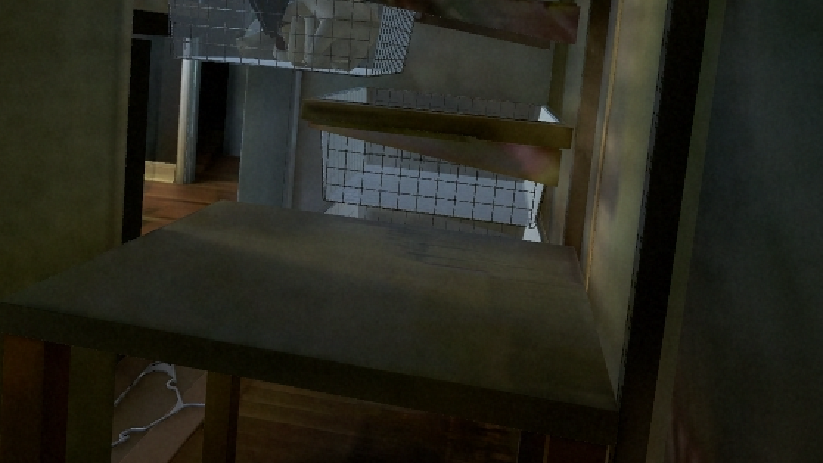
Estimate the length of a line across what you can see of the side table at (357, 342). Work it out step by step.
Actual span: about 57.8 cm
Edge pixels: (4, 342), (600, 342)
Span in pixels = 600 - 4 = 596 px
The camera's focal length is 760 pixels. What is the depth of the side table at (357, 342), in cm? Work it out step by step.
Depth = focal length * actual span / span in pixels = 760 * 57.8 / 596 = 73.7 cm
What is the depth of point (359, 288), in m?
0.86
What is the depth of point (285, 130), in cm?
188.9
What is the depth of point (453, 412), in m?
0.63
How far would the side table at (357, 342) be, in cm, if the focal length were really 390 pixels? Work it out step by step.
Depth = focal length * actual span / span in pixels = 390 * 57.8 / 596 = 37.8 cm
